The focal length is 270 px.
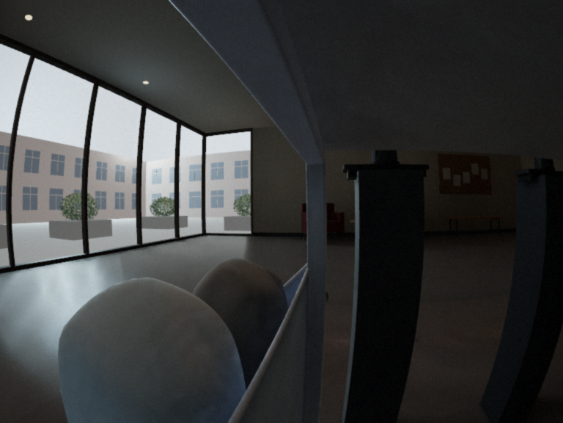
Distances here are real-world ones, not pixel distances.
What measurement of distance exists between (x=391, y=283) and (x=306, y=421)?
333 millimetres

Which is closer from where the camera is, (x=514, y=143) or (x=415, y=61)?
(x=415, y=61)

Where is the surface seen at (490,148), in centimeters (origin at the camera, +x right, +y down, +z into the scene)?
(23.3, -7.0, 22.5)

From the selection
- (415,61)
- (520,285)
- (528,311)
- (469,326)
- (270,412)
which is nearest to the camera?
(415,61)

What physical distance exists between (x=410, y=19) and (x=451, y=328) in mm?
1605

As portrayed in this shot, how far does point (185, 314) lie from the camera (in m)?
0.10

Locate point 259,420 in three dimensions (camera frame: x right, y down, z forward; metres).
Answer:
(-0.010, 0.098, 0.097)

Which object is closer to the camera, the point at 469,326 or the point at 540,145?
the point at 540,145

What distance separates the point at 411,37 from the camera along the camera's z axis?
3.08 inches

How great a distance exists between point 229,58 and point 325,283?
239mm

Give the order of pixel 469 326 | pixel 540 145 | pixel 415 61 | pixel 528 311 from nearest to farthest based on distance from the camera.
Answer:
1. pixel 415 61
2. pixel 540 145
3. pixel 528 311
4. pixel 469 326

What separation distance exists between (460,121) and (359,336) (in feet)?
1.64

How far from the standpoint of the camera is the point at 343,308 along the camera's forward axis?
1698mm

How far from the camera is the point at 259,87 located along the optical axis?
0.298 ft

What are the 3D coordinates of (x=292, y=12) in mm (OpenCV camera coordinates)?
(4, -67, 71)

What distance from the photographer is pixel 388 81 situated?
0.12m

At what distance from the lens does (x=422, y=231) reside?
494mm

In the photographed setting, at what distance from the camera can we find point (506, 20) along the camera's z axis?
5.2cm

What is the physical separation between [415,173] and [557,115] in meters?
0.40

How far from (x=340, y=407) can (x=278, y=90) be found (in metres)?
0.97

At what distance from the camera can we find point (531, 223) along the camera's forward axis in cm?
47.8

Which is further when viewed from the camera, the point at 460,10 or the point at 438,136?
the point at 438,136

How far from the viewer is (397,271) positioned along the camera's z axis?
1.660ft
